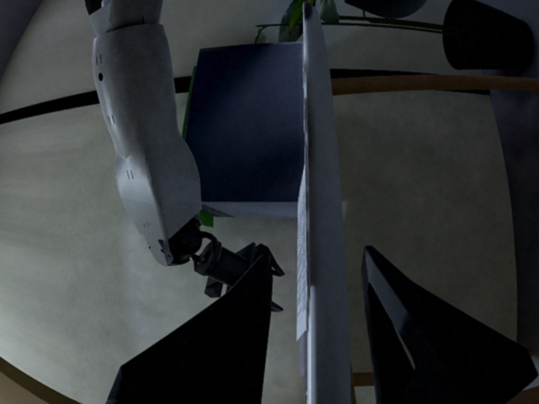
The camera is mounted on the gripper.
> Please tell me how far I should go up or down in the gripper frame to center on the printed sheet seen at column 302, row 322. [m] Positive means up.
-0.18
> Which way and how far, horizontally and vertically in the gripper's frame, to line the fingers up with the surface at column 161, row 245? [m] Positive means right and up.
-0.21, -0.17
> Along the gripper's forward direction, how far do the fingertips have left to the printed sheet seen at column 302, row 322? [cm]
9
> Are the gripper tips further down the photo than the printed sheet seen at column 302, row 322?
no
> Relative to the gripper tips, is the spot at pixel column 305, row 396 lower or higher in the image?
lower
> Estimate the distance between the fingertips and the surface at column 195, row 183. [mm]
323
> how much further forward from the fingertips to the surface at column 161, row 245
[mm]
192
